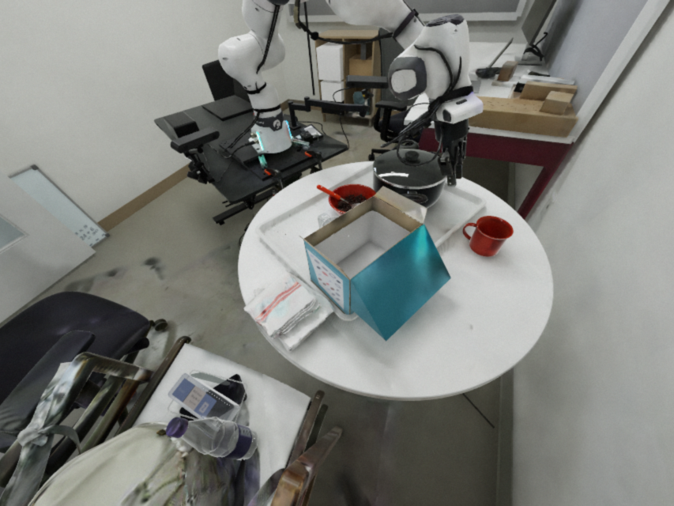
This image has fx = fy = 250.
### If I'm looking through this camera, how far away is the toy cookware box located at column 378, row 281?
513 mm

### If I'm looking through this camera, how far away is the white towel located at column 311, row 308?
584 mm

### If I'm looking through this camera, how far away is the red cup located at column 493, row 232?
739 mm

### If I'm looking through this camera, how far away is the monitor located at column 542, row 6?
1618 mm

### If I'm looking through this camera, how far away is the spot at pixel column 555, row 307?
951 mm

### If I'm looking through this camera, how far away is the clear water bottle located at column 221, row 441?
504 mm

